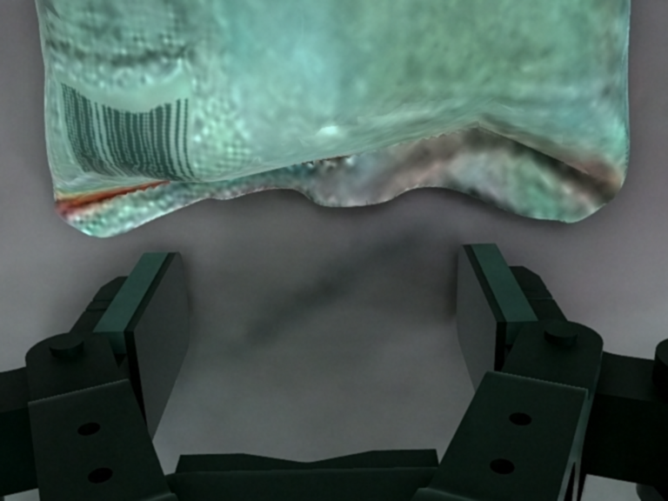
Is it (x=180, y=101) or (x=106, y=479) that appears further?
(x=180, y=101)

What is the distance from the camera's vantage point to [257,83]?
111 mm

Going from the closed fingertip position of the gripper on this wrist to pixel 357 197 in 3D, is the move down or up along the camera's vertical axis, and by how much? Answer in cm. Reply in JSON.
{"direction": "up", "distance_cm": 1.9}

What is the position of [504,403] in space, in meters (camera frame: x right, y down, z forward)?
(0.020, 0.018, 0.089)

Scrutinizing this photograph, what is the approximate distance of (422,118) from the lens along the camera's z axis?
4.92 inches

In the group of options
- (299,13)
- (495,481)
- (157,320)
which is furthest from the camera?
(157,320)

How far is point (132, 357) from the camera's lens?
0.123 metres

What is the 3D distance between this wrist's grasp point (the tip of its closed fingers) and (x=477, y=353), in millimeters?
36

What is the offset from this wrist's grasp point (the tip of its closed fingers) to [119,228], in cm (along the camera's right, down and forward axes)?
(-4.2, -1.4, 0.2)

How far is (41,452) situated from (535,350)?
6.7 centimetres

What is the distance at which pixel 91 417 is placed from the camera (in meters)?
0.088

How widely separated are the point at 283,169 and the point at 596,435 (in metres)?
0.075

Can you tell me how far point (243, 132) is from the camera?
115 mm

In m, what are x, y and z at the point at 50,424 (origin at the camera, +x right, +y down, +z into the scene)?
(-0.032, 0.020, 0.087)

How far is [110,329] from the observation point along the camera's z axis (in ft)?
0.399

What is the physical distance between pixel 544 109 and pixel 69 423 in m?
0.088

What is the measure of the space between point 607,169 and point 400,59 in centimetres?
5.2

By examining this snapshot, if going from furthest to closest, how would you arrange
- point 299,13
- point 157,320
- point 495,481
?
point 157,320 → point 299,13 → point 495,481

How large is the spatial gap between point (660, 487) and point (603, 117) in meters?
0.061

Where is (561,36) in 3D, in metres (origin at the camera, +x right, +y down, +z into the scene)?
(0.036, -0.033, 0.120)

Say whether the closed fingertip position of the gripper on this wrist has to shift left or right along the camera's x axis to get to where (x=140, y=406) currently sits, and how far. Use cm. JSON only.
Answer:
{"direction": "left", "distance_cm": 2.9}

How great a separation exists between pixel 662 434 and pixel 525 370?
22mm

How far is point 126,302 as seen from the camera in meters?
0.131

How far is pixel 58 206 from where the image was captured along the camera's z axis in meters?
0.156

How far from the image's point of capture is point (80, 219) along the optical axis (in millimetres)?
157

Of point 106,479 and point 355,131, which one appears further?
point 355,131
